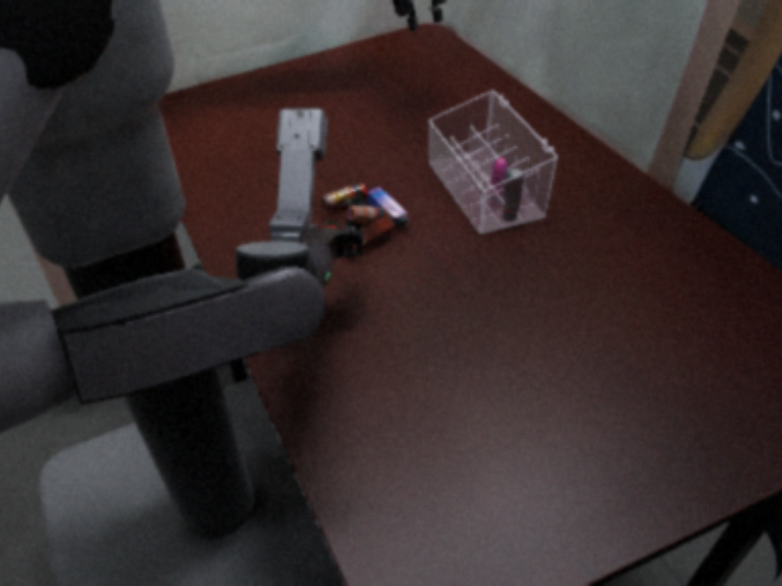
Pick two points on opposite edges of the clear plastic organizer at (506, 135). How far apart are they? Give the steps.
Actual size ≈ 12.8 cm
Edge pixels: (452, 193), (535, 134)
Apparent size = sqrt((535 - 452)^2 + (193 - 134)^2) = 102 px
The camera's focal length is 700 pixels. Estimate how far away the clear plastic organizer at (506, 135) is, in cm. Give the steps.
Distance = focal length * actual size / apparent size = 700 * 12.8 / 102 = 87.8 cm
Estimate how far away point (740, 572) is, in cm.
127.9
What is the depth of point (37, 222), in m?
0.635
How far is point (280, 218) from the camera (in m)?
0.614
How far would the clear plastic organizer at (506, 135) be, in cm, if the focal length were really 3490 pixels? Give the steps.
Distance = focal length * actual size / apparent size = 3490 * 12.8 / 102 = 438.0 cm
